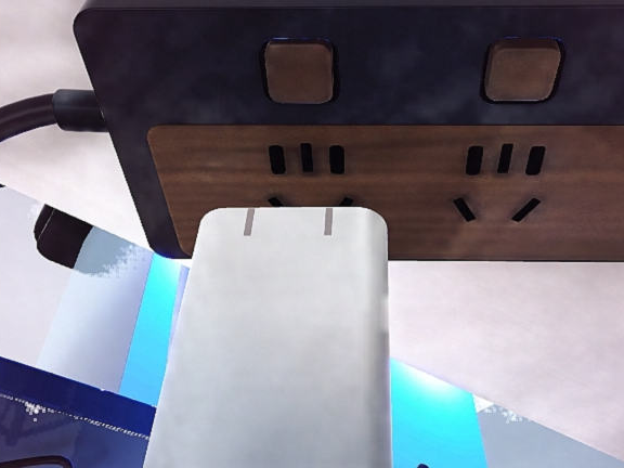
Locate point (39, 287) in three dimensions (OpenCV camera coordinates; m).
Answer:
(-0.588, 0.116, 1.514)

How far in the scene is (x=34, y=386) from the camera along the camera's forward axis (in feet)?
1.03

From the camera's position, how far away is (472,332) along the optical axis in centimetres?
24.4

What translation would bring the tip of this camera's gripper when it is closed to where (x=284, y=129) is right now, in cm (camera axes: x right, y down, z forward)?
(-0.2, -6.1, 3.5)

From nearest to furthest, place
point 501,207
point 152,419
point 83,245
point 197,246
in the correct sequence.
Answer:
point 197,246 < point 501,207 < point 152,419 < point 83,245

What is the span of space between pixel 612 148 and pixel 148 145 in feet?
0.32

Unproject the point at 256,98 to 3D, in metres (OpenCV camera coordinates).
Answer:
(-0.011, -0.027, 0.135)

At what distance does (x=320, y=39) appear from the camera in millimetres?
126

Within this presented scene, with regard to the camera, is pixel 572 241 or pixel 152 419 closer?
pixel 572 241

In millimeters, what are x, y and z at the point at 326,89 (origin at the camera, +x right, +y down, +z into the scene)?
(3, -28, 130)

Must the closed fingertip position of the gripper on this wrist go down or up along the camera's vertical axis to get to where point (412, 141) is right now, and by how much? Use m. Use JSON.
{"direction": "up", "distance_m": 0.059}

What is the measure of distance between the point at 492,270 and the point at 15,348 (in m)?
1.70

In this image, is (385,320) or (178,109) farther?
(178,109)

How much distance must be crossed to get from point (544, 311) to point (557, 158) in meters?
0.11

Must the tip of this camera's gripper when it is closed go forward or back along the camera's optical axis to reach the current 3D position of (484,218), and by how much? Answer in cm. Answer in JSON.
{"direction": "forward", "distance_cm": 5.0}

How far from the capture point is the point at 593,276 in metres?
0.22

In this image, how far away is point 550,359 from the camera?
0.834ft

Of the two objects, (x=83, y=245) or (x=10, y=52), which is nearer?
(x=10, y=52)

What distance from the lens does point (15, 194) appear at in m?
1.30

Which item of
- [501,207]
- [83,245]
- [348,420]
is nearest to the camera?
[348,420]

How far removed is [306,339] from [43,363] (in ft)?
2.99

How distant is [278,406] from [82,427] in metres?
0.27

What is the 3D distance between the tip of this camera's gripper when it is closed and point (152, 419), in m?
0.25

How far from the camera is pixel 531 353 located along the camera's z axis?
0.25 m

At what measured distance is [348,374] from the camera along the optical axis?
0.294ft

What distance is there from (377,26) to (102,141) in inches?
3.81

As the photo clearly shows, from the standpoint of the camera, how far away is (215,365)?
92mm
